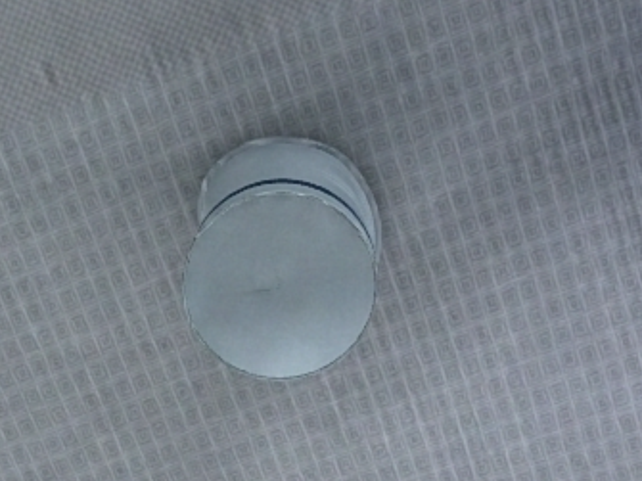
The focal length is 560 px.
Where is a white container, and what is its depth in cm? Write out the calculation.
Pixel: (315, 242)
Opposite edges: (188, 251), (377, 265)
Size in the image = √((377 − 188)² + (265 − 251)²) = 190 px
True size ≈ 4.9 cm
Distance from the camera = focal length × true size ÷ size in the image = 560 × 4.9 ÷ 190 = 14.4 cm
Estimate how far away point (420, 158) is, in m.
0.22
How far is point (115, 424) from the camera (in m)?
0.24
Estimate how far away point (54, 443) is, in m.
0.24
